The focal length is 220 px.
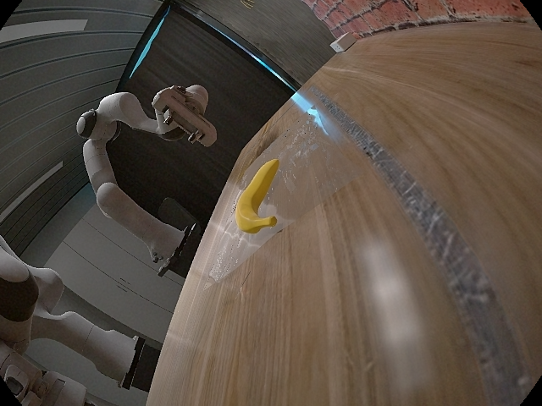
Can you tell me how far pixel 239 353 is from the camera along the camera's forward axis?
0.171 metres

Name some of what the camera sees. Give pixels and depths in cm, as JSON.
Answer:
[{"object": "yellow banana", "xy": [250, 200], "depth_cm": 33.1}, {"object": "white box", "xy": [345, 38], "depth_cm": 61.2}]

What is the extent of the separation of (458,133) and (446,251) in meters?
0.094

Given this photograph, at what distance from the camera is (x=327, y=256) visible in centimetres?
16.9

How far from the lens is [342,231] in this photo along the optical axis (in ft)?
0.565

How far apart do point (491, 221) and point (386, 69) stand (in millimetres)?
316

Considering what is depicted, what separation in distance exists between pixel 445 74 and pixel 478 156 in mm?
134

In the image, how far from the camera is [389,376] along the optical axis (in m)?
0.073

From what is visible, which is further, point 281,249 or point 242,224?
point 242,224

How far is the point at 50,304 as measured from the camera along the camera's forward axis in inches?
13.80

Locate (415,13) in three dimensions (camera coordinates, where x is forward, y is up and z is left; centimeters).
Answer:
(24.2, 35.9, -27.3)

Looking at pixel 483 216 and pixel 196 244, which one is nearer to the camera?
pixel 483 216

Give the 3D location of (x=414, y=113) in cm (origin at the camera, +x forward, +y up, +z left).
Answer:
(17.3, 8.7, -14.1)

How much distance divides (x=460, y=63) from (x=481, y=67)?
0.035 m

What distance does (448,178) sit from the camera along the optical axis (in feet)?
0.364

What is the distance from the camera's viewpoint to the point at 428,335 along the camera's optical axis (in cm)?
7.2

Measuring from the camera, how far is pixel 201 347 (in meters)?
0.228

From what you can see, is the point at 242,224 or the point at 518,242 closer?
the point at 518,242
